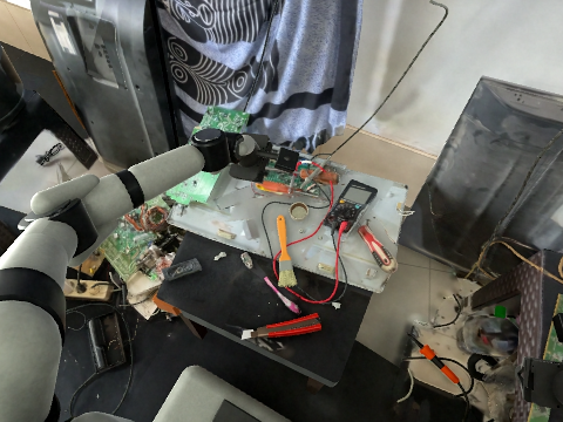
* **the black multimeter at 334,223 z-depth:** 0.9 m
* **range delta the orange soldering iron at 446,371 minus the dark grey oblong block at 182,269:** 0.3 m
* **the clear plastic jar at 487,338 observed depth:** 1.2 m
* **range to the spot at 448,322:** 1.3 m
